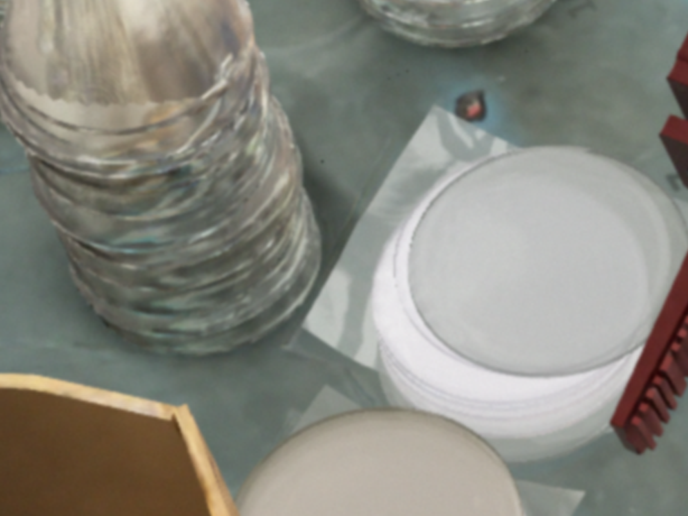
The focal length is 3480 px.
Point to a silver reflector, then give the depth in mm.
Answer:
(111, 27), 983 mm

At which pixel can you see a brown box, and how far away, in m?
(15, 495), 0.920 m

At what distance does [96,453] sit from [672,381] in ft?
0.491

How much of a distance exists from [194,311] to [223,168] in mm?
57

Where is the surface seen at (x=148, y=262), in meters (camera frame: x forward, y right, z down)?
(1.052, -0.059, 0.001)

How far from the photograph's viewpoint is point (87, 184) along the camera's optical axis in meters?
1.023

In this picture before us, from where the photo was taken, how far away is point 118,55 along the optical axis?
0.987 m

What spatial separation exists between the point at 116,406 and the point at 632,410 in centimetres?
13.5

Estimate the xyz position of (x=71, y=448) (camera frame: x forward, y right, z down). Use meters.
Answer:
(0.880, -0.069, 0.048)

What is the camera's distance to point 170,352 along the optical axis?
1.088 metres

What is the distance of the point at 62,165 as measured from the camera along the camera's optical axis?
1.013 metres

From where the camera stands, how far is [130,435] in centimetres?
86.1

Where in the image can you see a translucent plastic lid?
(513, 285)

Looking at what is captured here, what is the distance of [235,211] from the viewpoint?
1.048 m

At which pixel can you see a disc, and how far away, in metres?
[567, 417], 1.044 metres

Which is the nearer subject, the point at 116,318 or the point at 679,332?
the point at 679,332

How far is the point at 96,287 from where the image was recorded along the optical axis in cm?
108.1

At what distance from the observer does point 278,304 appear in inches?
42.84

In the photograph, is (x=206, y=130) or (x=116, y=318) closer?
(x=206, y=130)

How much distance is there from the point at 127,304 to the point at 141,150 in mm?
86

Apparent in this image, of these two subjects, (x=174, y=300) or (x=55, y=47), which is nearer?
(x=55, y=47)
